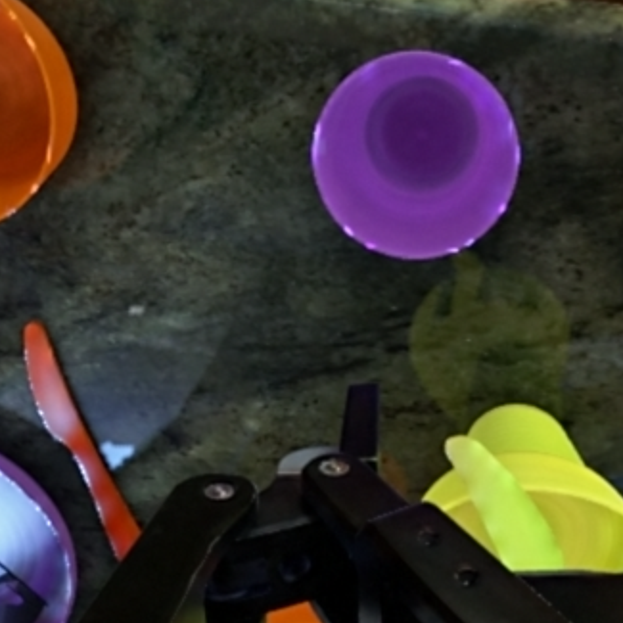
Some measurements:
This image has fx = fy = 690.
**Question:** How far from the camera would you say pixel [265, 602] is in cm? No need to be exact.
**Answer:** Pixel [265, 602] sits about 11cm away.

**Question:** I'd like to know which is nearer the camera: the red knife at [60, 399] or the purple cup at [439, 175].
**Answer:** The purple cup, by the look of it.

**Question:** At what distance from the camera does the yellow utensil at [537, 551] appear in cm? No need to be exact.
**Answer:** Depth: 24cm.

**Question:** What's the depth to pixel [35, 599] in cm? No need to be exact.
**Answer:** Around 49cm.

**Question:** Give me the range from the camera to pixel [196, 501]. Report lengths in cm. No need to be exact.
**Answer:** Close to 11cm.

